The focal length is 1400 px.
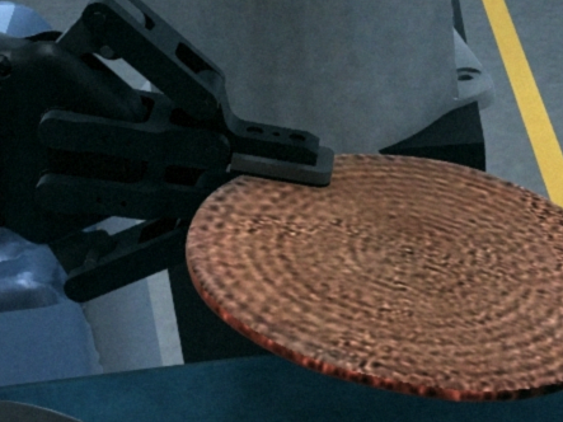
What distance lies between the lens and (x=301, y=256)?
18.70 inches

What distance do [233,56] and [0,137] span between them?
0.494 ft

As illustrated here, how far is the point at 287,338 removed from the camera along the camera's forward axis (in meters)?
0.43

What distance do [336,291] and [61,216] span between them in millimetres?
130

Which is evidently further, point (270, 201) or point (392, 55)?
point (392, 55)

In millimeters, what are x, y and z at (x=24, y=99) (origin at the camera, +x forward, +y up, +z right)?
(512, 40, -93)

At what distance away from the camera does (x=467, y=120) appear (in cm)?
66.7

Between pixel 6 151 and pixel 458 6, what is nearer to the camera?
pixel 6 151

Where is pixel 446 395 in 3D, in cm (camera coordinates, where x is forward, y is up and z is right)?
(41.9, -5.6, 5.0)

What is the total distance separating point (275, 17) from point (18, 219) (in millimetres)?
158

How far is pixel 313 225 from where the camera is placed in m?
0.49

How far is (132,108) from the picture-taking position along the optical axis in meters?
0.52

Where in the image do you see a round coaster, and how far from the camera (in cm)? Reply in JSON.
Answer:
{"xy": [399, 258], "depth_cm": 48.1}

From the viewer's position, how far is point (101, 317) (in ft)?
2.54

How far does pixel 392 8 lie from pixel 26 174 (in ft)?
0.66

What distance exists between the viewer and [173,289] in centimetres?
68.0

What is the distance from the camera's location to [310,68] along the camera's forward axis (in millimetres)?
632

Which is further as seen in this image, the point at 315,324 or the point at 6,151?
the point at 6,151
